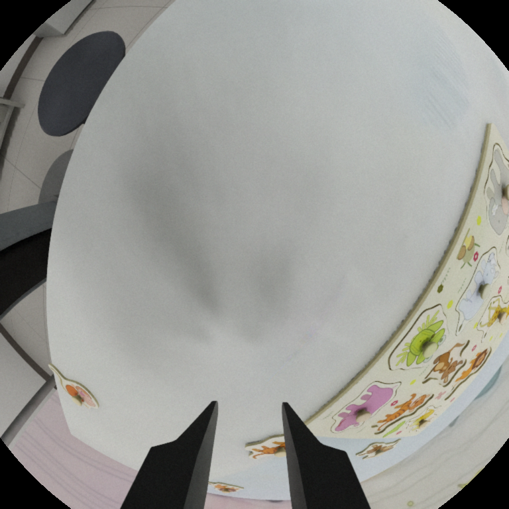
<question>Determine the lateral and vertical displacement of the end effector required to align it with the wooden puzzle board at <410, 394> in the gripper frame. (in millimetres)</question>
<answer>Right: 138 mm, down: 65 mm.</answer>
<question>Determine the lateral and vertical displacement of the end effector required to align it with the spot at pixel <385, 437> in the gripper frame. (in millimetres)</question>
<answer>Right: 148 mm, down: 148 mm.</answer>
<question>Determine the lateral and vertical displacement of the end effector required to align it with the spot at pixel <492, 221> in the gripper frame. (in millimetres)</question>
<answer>Right: 173 mm, up: 81 mm.</answer>
